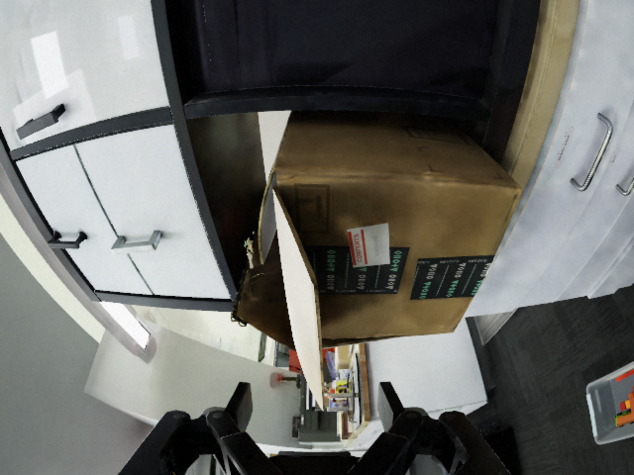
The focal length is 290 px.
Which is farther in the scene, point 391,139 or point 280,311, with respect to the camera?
point 280,311

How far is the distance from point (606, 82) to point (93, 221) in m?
0.740

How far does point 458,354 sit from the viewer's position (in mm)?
1611

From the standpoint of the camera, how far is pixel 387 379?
153.3cm

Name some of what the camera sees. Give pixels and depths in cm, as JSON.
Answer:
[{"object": "counter drawer", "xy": [581, 287], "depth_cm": 49.1}, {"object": "white drawer", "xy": [139, 157], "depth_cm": 30.8}, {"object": "brown cardboard box", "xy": [389, 185], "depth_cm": 22.9}]

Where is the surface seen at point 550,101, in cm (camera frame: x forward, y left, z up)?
(22.5, -25.5, 14.9)

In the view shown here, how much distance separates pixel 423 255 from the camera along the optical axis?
0.280 metres

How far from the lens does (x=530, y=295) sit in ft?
1.612

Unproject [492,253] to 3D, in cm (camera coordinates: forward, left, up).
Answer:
(27.6, -18.9, -1.8)

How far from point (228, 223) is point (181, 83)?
0.234 m

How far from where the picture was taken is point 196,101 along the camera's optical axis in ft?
0.899

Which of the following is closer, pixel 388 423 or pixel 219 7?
pixel 388 423

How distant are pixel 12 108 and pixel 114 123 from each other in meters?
0.208

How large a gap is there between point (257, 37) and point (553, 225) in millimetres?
467

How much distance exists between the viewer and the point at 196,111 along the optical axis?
10.71 inches

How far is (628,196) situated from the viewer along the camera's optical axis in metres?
0.303

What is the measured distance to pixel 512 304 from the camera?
0.496 metres

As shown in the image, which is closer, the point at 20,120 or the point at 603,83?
the point at 603,83
